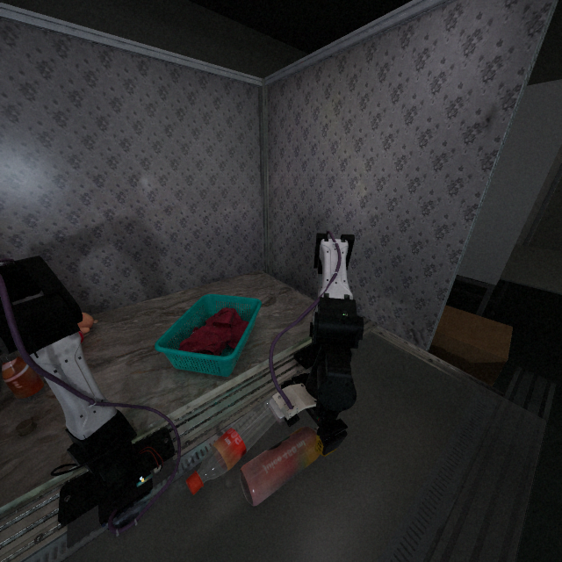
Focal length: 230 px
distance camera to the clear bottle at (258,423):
20.8 inches
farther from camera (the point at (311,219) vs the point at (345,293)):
the point at (311,219)
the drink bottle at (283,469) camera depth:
17.5 inches
